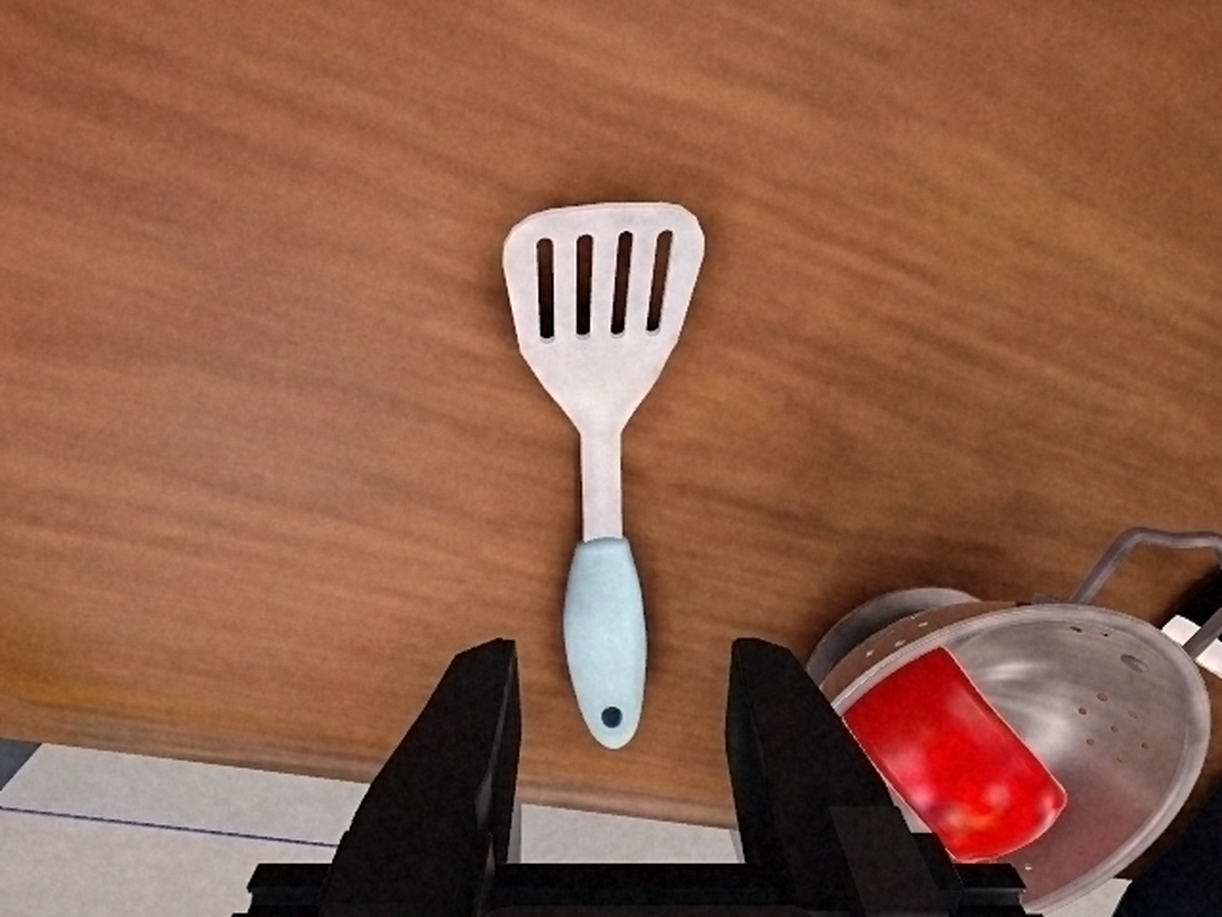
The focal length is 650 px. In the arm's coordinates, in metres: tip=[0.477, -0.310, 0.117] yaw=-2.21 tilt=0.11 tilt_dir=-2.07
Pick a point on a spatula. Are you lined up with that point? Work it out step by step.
Spatula: pixel (615, 637)
Going straight down, the gripper lands at: (612, 609)
Offset right in the picture ~ 0.000 m
Offset up in the picture ~ -0.007 m
Picture right, in the arm's axes = (cos(yaw), sin(yaw)) = (cos(-2.21), sin(-2.21)) = (-0.597, -0.803)
Picture up, in the arm's axes = (-sin(yaw), cos(yaw)) = (0.803, -0.597)
Move = offset right * picture right + offset up * picture up = 0.000 * (-0.597, -0.803) + (-0.007) * (0.803, -0.597) = (-0.006, 0.004) m
New position = tip + move = (0.477, -0.310) + (-0.006, 0.004) = (0.471, -0.306) m
Distance to move = sqrt((-0.006)**2 + 0.004**2) = 0.007 m
Lined up (within 0.02 m)? 0.007 < 0.02, so yes
